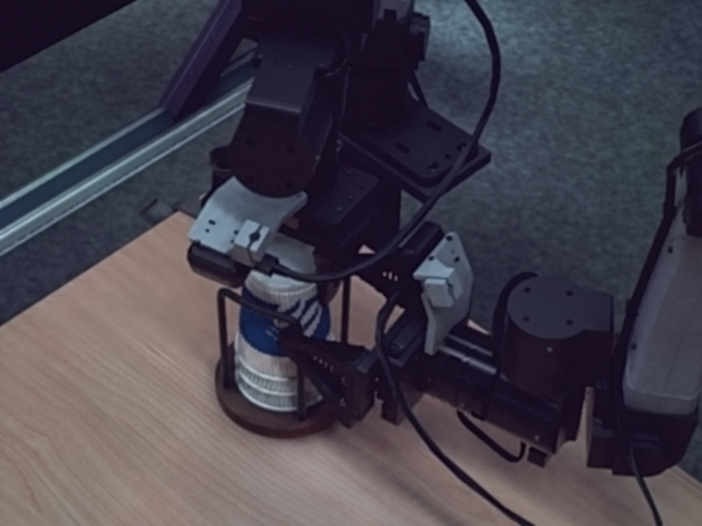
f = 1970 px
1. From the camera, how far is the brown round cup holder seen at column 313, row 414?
4.8 feet.
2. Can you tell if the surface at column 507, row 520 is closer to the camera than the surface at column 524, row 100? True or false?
True.
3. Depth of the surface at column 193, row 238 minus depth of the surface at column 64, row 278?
-3.6 feet.
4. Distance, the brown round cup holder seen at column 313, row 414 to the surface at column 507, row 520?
0.5 feet.
